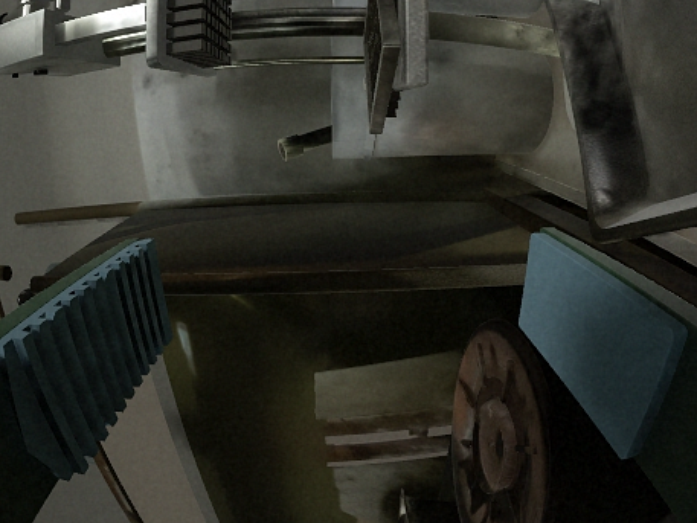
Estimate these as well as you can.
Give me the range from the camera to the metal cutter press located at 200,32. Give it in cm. 19.4 centimeters.
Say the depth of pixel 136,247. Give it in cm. 7.4 centimeters.
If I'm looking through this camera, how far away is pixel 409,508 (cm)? 45.7 centimeters.
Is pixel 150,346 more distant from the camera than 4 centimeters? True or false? True.
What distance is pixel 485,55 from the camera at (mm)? 368 millimeters.
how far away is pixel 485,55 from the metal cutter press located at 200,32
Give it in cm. 29.9 centimeters.
